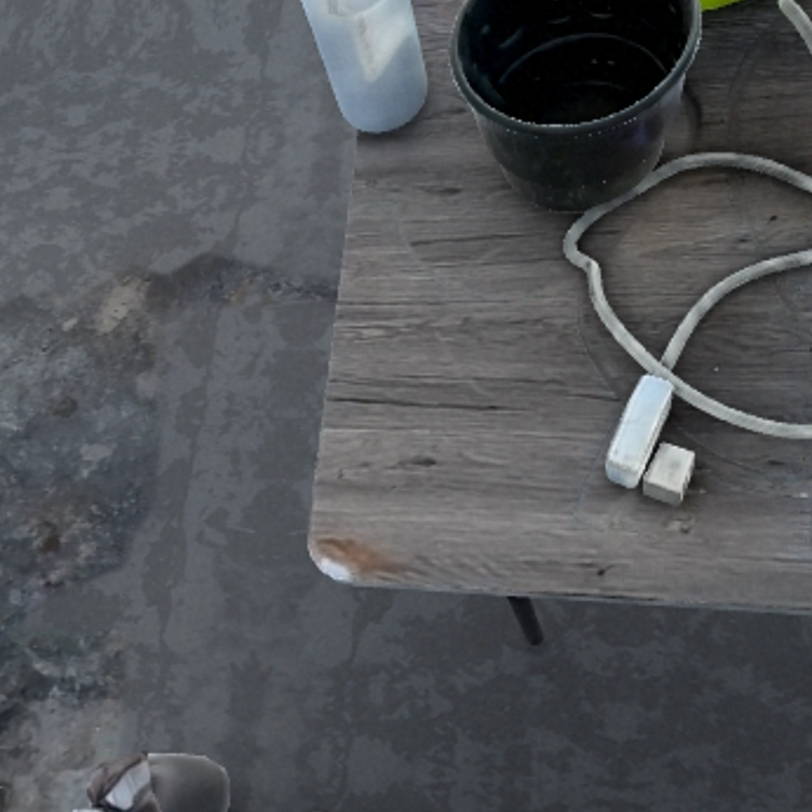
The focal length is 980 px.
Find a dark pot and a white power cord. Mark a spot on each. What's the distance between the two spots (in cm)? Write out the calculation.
Dark pot: at (587, 109), depth ≈ 78.4 cm
White power cord: at (702, 400), depth ≈ 66.4 cm
Gap across the image ≈ 24.8 cm
Depth gap = 78.4 - 66.4 = 12.0 cm
Total distance = √(gap across the image² + depth gap²) = √(24.8² + 12.0²) = 27.6 cm
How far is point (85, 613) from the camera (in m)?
1.536
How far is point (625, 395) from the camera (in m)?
0.717
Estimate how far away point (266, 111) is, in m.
1.774
